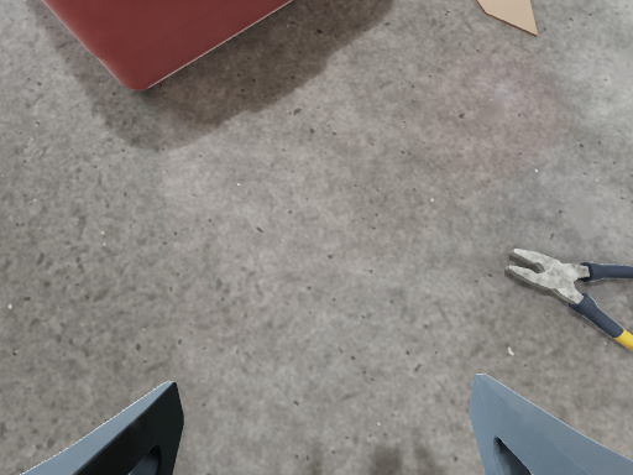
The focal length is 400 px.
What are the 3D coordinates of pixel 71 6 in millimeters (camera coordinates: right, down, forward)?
(-185, -174, 303)

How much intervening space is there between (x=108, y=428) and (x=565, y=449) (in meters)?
0.08

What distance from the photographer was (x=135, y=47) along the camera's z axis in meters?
0.36

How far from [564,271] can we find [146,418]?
15.21 inches

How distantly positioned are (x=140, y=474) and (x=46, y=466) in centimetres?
3.0

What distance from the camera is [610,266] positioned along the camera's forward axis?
36.9cm

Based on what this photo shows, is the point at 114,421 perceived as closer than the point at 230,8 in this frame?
Yes

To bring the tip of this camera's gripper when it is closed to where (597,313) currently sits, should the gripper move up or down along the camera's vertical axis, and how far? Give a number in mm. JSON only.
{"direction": "down", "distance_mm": 26}

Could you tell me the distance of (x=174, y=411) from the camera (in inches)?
4.05

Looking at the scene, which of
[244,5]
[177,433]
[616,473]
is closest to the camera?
[616,473]

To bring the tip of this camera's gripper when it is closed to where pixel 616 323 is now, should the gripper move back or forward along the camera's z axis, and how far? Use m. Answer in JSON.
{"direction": "forward", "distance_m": 0.253}

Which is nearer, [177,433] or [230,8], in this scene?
[177,433]

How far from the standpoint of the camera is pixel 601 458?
0.208 feet

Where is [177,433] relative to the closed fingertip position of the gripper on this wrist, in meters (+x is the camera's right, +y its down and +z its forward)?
(-0.038, 0.009, -0.002)

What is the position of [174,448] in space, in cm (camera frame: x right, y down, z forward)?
(-3.6, 5.4, 10.2)

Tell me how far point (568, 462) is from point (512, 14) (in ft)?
1.64

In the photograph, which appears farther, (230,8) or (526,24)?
(526,24)

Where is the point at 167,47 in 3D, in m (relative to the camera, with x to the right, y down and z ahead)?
(-0.145, -0.184, 0.390)

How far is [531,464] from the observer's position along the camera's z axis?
0.08 meters

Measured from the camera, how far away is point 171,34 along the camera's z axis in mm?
378

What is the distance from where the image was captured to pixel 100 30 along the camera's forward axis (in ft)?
1.08

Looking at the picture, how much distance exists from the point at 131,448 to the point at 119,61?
38.6 centimetres

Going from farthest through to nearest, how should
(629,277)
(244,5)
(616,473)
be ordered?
(244,5) → (629,277) → (616,473)

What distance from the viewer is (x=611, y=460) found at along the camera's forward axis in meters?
0.06

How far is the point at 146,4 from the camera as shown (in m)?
0.33

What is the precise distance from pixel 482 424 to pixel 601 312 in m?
0.34

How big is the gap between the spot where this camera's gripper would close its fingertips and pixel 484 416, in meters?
0.04
